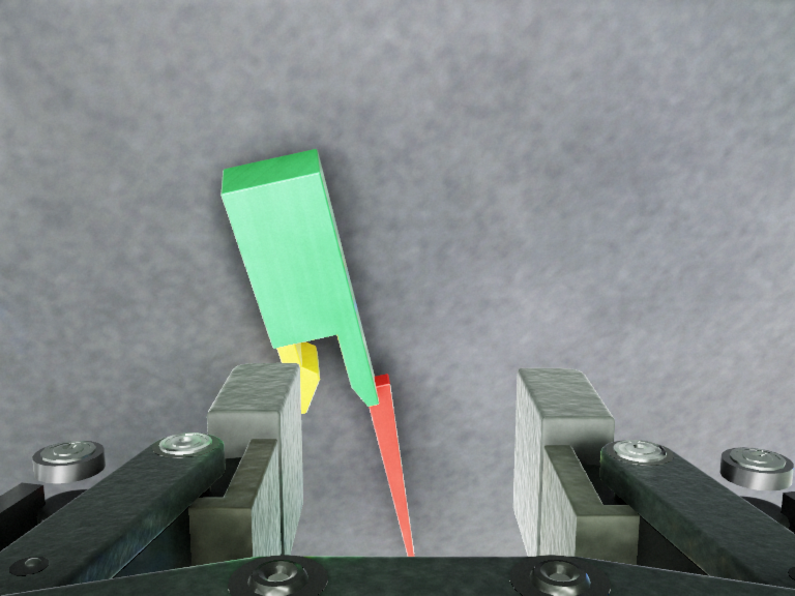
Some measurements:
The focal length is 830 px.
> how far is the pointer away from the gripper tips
3.4 cm
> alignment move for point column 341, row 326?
1.0 cm left, 0.7 cm up
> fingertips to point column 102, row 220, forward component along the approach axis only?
2.7 cm
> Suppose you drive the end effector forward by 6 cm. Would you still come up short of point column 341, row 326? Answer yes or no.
no
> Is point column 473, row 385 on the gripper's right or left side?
right
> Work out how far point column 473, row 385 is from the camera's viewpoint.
15.1 cm
